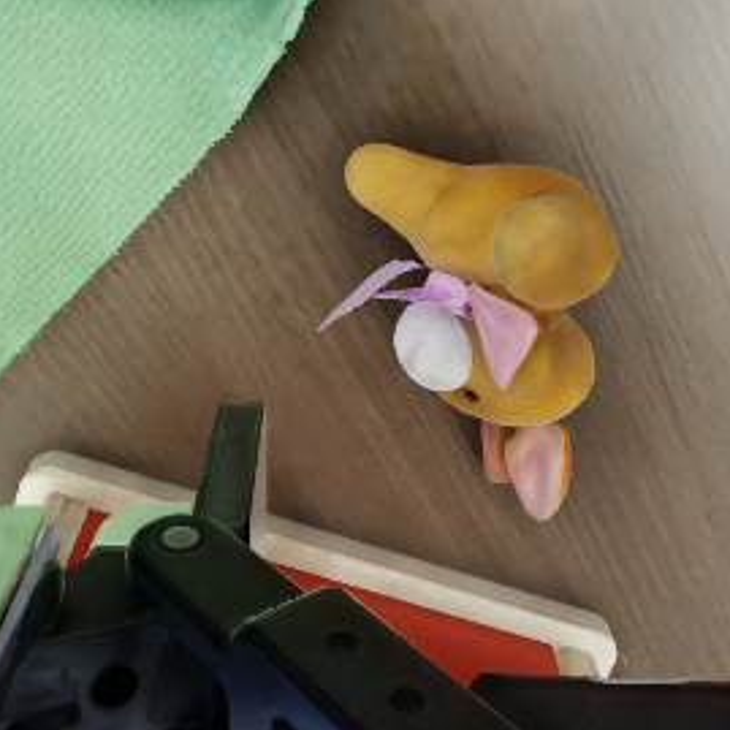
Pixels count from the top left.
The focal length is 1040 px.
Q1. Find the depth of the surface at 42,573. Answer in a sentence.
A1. Along the camera's viewing axis, the surface at 42,573 is 10.9 cm out.

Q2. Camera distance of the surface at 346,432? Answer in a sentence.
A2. Relative to the camera, the surface at 346,432 sits at a depth of 24.2 cm.

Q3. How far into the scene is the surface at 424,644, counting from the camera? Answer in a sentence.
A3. The camera sees the surface at 424,644 at a depth of 23.6 cm.

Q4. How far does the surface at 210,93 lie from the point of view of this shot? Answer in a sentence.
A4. Measured from the camera, the surface at 210,93 is 20.6 cm away.

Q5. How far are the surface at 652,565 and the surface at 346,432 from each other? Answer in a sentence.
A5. The surface at 652,565 and the surface at 346,432 are 8.3 cm apart.

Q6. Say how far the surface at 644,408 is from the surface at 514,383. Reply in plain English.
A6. Straight-line distance, the surface at 644,408 to the surface at 514,383: 6.5 cm.

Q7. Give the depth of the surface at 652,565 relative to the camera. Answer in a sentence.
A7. The picture puts the surface at 652,565 at a depth of 25.8 cm.

